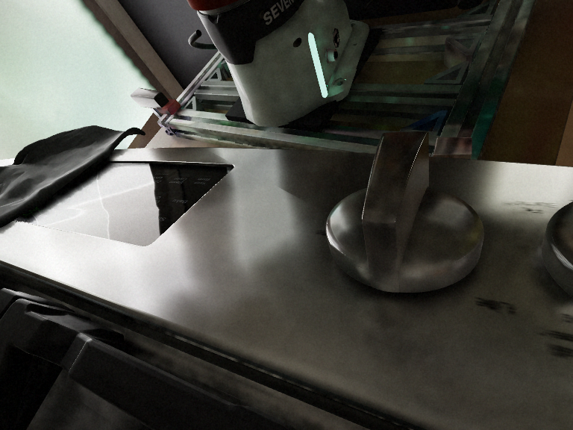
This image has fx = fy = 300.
Q: So how far away from us is the spot at pixel [78, 341] in this picture, in m? Number only.
A: 0.111
Q: Tell me which of the spot at pixel [300, 273] and the range knob at [406, 220] is more distant from the lens.
A: spot at pixel [300, 273]
Q: Measure how far the gray towel at [38, 177] and the range knob at [406, 220] are from each other. Report lengths in m. Number only.
A: 0.331
Q: Tell me the distance from the viewpoint to the gray towel at [38, 177]. Report lengths in m. Number only.
A: 0.280
Q: How far into the scene is the spot at pixel [480, 310], counting from the camera, in m? Number only.
A: 0.084
Q: For the spot at pixel [375, 162] and the spot at pixel [14, 339], which is farther from the camera?
A: spot at pixel [14, 339]
